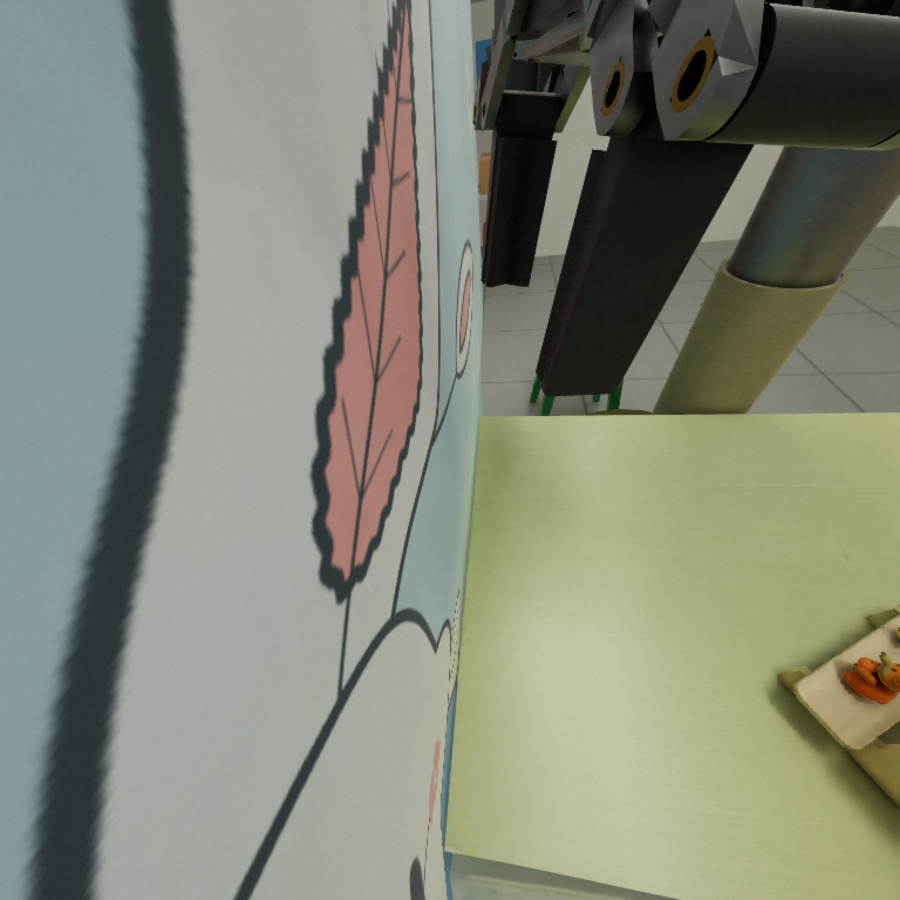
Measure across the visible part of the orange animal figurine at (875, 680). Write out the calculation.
Actual size: about 4.5 cm
Edges: (858, 696), (894, 663)
Size in the image = sqrt((894 - 858)^2 + (696 - 663)^2) = 49 px
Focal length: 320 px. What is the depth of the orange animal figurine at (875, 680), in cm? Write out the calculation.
Depth = focal length * actual size / size in the image = 320 * 4.5 / 49 = 29.4 cm
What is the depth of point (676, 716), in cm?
34.6
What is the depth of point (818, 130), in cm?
4.0
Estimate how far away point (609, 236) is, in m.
0.065
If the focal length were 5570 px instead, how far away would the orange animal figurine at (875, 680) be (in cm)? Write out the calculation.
Depth = focal length * actual size / size in the image = 5570 * 4.5 / 49 = 511.5 cm
